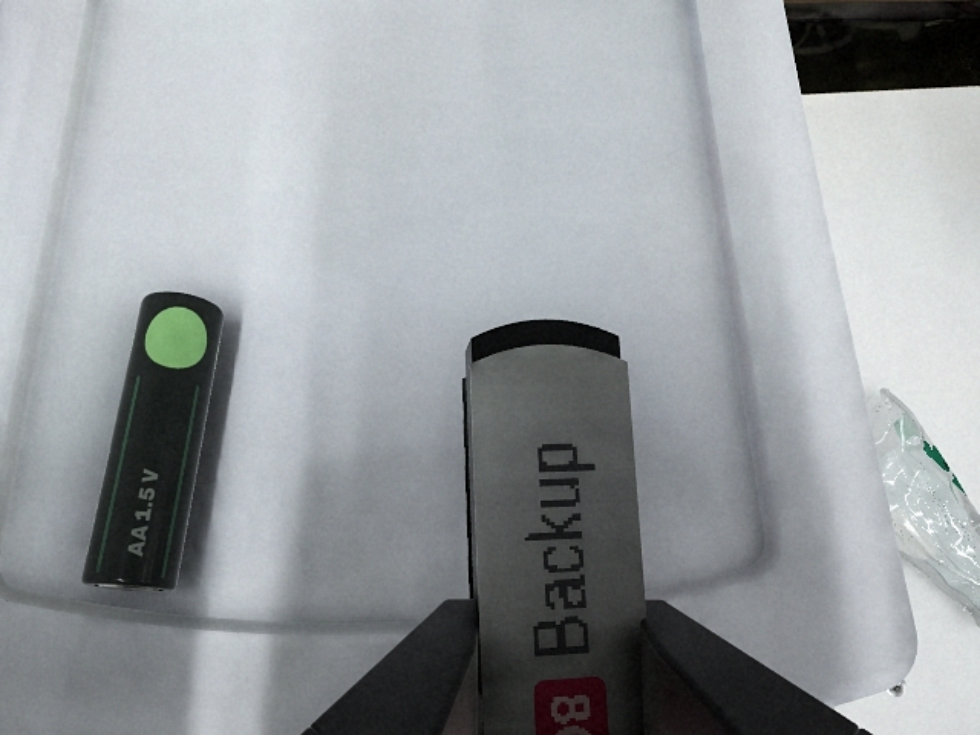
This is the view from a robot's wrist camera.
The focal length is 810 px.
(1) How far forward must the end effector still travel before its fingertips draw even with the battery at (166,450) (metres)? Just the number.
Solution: 0.035
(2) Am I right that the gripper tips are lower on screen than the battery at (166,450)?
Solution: yes
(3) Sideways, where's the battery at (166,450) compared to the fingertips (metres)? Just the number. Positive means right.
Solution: -0.059
